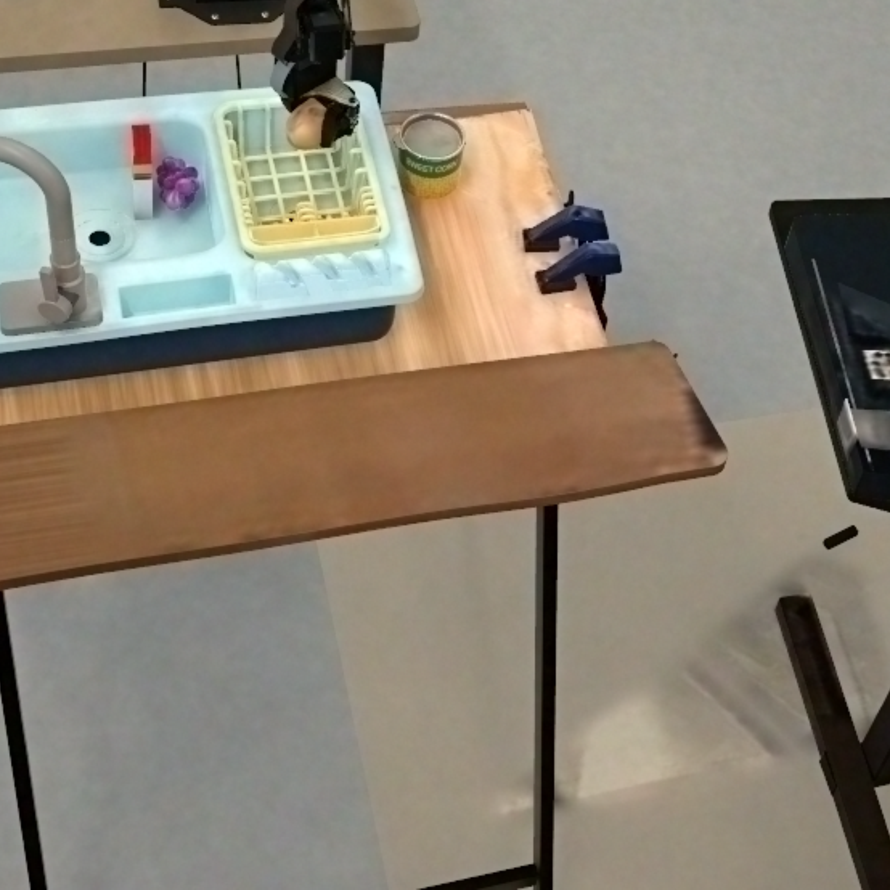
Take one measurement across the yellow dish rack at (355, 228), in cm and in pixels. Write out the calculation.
Actual size: about 13.1 cm
Opposite edges: (228, 190), (373, 159)
Size in the image = sqrt((373 - 228)^2 + (190 - 159)^2) = 148 px
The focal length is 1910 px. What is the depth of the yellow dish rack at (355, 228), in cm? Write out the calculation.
Distance = focal length * actual size / size in the image = 1910 * 13.1 / 148 = 169.1 cm
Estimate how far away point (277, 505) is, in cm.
146.3
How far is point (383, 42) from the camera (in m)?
2.000
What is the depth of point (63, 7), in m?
1.923
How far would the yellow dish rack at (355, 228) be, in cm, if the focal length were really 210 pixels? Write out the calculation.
Distance = focal length * actual size / size in the image = 210 * 13.1 / 148 = 18.6 cm
